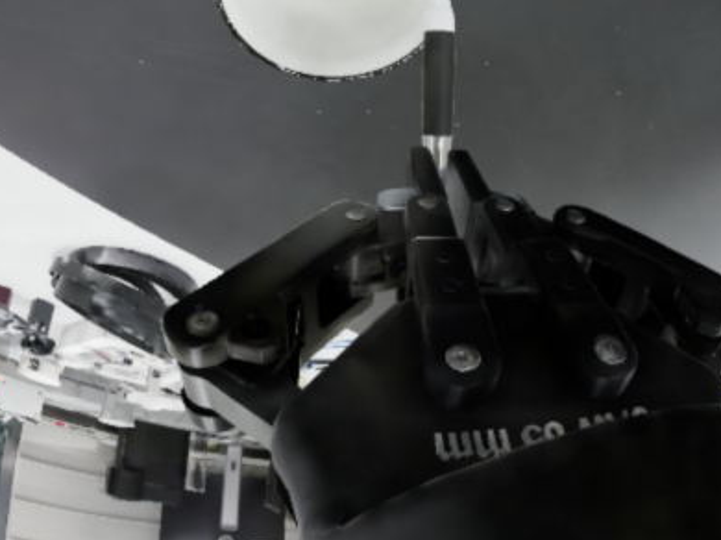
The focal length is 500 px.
> Which of the black coiled band located at (x=80, y=298) and the point at (x=298, y=280) is at the front, depth-wise?
(A) the point at (x=298, y=280) (B) the black coiled band located at (x=80, y=298)
(A)
> In terms of distance from the camera, by what margin does the point at (x=213, y=228) exceed the point at (x=599, y=141)?
(A) 2.2 in (B) 1.1 in (C) 9.6 in (D) 4.6 in
(D)
> Work out how far the point at (x=631, y=41) is from the camera's viewpoint.
(A) 5.7 in (B) 2.9 in (C) 11.3 in (D) 22.5 in
(C)
> Work out how far the point at (x=322, y=152) is from the camera's viewpoint.
(A) 44.5 in (B) 15.6 in (C) 26.3 in
(B)
> So how far away from us is the point at (x=204, y=215) in this picture?
(A) 38.9 in (B) 18.9 in (C) 27.1 in
(B)
> Depth of the point at (x=670, y=392) from the viewer?
(A) 1.8 in (B) 5.0 in (C) 3.0 in
(C)
> Kindly provide the distance between the point at (x=599, y=141) and the black coiled band located at (x=80, y=298).
(A) 23.8 in (B) 48.0 in
(A)
